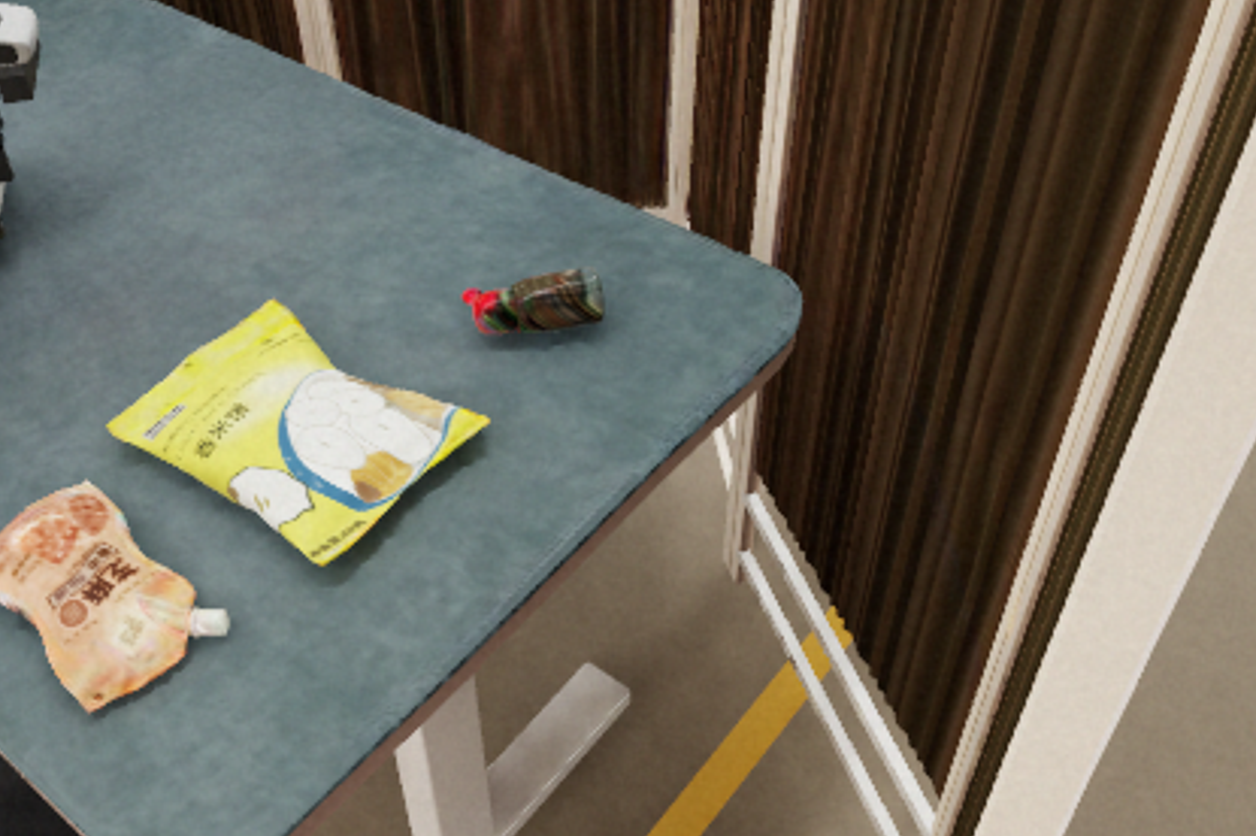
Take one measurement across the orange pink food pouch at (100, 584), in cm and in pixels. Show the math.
True size ≈ 8.9 cm
Endpoints: (40, 635), (141, 551)
Apparent size = √((141 - 40)² + (635 - 551)²) = 131 px
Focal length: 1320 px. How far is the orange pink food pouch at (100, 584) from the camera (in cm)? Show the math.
Distance from the camera = focal length · true size / apparent size = 1320 · 8.9 / 131 = 89.7 cm
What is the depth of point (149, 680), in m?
0.88
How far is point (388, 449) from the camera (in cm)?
98.8
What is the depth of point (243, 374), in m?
1.05
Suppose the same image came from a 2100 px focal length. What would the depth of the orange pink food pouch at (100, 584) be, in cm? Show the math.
Distance from the camera = focal length · true size / apparent size = 2100 · 8.9 / 131 = 142.7 cm
